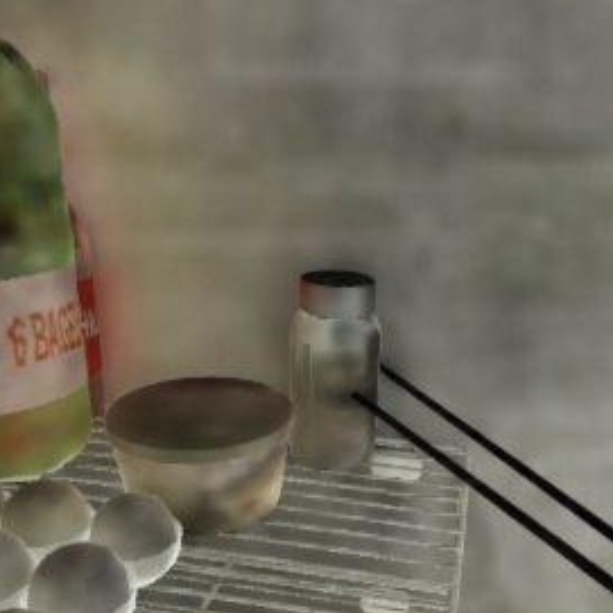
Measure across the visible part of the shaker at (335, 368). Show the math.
Actual size ≈ 14.4 cm
Edge pixels: (335, 269), (335, 469)
Size in the image = 469 - 269 = 200 px
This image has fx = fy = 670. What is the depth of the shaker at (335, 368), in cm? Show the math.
Distance from the camera = focal length · actual size / size in the image = 670 · 14.4 / 200 = 48.2 cm
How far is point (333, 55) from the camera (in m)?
0.454
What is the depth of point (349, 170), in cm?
48.1
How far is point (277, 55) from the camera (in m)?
0.459
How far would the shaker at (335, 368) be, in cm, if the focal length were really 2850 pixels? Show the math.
Distance from the camera = focal length · actual size / size in the image = 2850 · 14.4 / 200 = 205.2 cm
